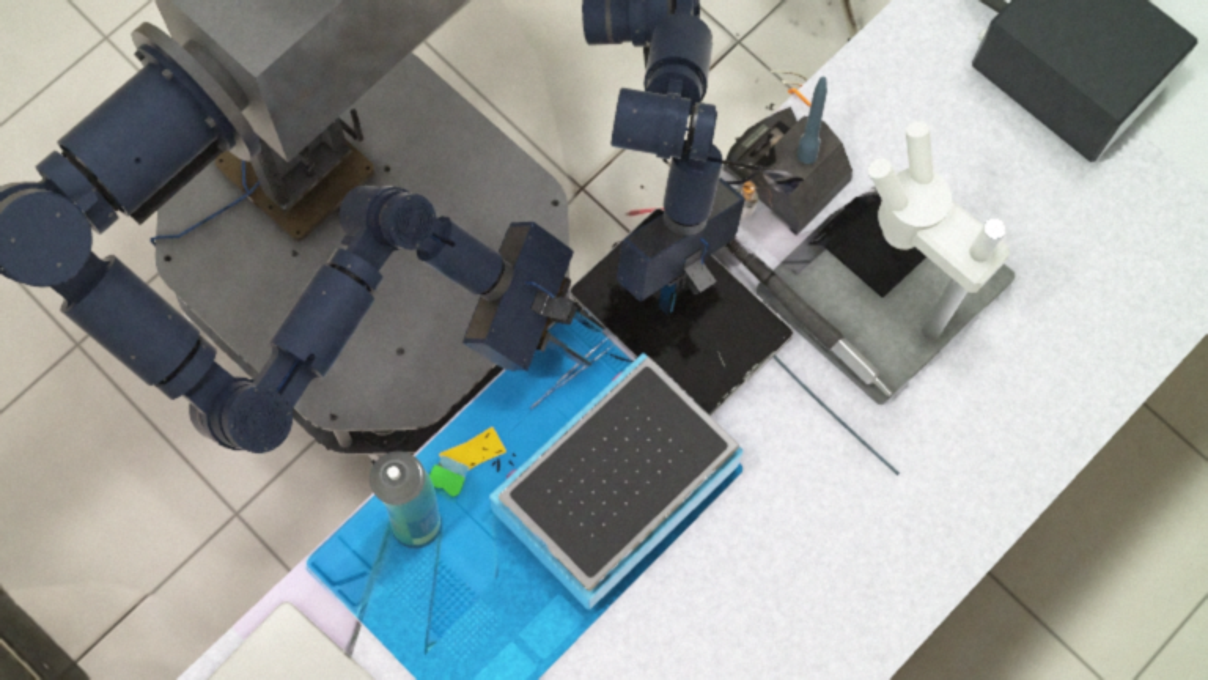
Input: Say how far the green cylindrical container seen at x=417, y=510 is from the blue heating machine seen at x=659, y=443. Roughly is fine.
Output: 1 ft
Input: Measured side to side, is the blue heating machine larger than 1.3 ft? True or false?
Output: false
